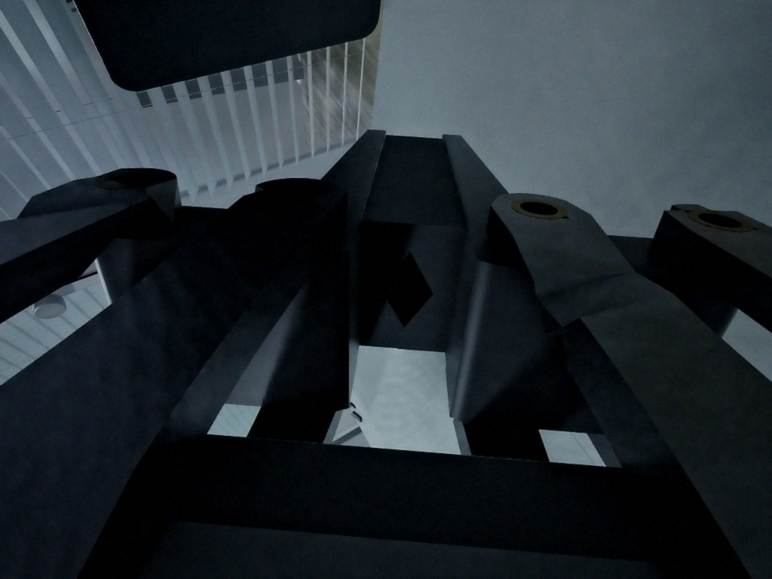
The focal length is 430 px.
Current distance from fingertips to point (x=216, y=16) (inches)? Answer in JSON.
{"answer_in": 12.5}

Horizontal alignment with point (x=139, y=8) requires moving which way, left or right? Answer in JSON.
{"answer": "left"}

Across and up/down, how far is point (x=165, y=47) from where the TCP is pointing (inches)? Answer in JSON. Use signs: + is right and down.
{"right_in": -7.5, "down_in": -0.9}

At what distance from the camera does point (x=139, y=8) appear (inches)? Answer in JSON.
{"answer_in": 11.8}

Question for the scene: gripper goes 20 in ahead in its facing direction — is point (x=165, y=47) still beyond it? Answer in JSON.
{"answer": false}

In the end effector frame, what up/down move lines me up with point (x=139, y=8) (inches)? Answer in JSON. Use signs: + is down.
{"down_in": -1.8}

